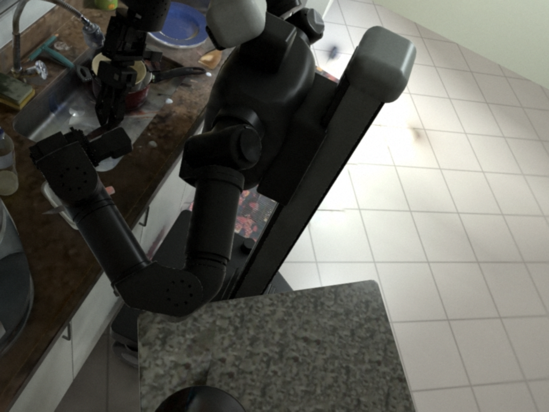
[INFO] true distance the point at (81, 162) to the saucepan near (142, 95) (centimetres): 91
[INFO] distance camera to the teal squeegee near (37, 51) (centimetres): 156
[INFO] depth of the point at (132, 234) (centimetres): 92
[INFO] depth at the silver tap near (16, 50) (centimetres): 142
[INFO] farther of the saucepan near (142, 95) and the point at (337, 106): saucepan near (142, 95)
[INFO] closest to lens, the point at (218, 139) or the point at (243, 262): point at (218, 139)
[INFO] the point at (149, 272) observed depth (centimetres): 85
